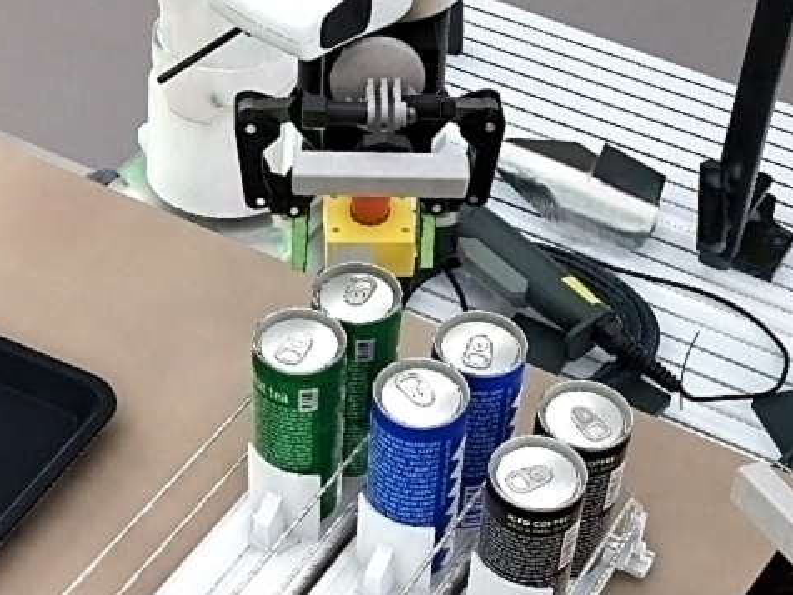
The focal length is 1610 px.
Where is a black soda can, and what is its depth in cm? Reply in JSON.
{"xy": [513, 527], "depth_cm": 83.9}
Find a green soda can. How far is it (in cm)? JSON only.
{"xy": [299, 397], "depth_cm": 87.9}
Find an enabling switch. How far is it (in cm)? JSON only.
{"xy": [592, 325], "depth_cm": 128.0}
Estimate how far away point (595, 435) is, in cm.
86.6
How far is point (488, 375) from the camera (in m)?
0.871
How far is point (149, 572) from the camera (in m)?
0.949
